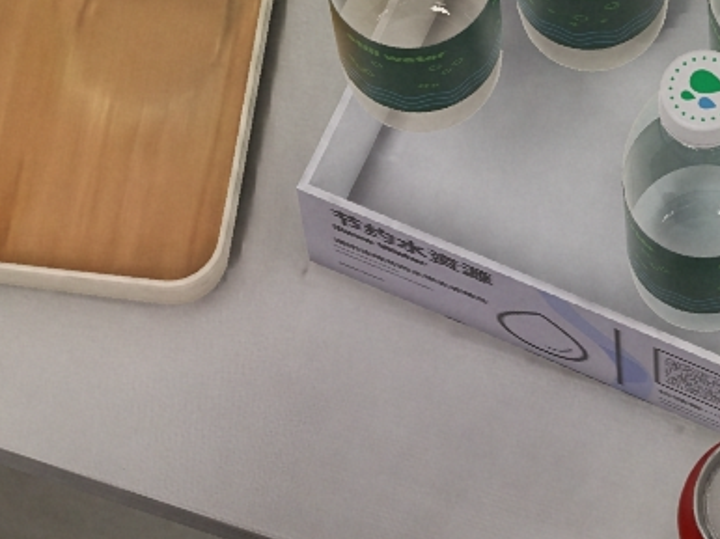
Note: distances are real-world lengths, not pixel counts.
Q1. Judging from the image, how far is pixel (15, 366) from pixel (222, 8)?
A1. 0.17 meters

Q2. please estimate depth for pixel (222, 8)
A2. 2.09 meters

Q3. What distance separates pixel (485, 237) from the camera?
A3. 2.05 meters

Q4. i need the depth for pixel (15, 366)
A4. 2.05 meters

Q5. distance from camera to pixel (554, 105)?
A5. 2.07 meters

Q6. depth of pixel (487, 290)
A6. 1.99 meters

